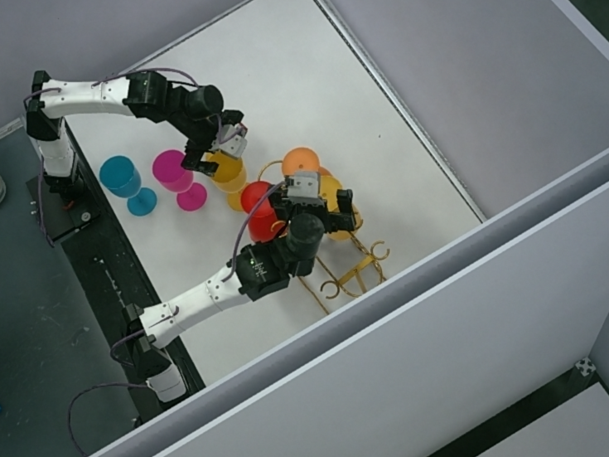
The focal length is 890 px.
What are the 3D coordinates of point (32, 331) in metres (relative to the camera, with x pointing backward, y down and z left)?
(-2.044, 0.237, 0.628)

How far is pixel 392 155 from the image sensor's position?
80.55 inches

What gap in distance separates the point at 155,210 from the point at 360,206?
48.9cm

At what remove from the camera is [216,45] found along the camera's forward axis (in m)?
2.25

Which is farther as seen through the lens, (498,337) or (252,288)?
(252,288)

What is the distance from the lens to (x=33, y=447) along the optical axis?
1938mm

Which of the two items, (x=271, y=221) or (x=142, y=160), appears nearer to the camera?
(x=271, y=221)

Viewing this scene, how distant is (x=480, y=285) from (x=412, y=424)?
0.53 meters

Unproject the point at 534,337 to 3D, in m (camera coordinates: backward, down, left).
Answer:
(-1.405, 0.172, -0.364)

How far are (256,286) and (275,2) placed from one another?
41.29 inches

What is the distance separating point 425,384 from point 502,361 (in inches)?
8.13

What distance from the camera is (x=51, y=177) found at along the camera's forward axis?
6.561ft

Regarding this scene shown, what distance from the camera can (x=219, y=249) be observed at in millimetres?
2034

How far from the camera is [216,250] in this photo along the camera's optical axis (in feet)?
6.68

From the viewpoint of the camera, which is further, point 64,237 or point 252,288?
point 64,237

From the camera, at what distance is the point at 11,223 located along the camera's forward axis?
216.4cm

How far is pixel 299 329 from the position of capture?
1928 mm
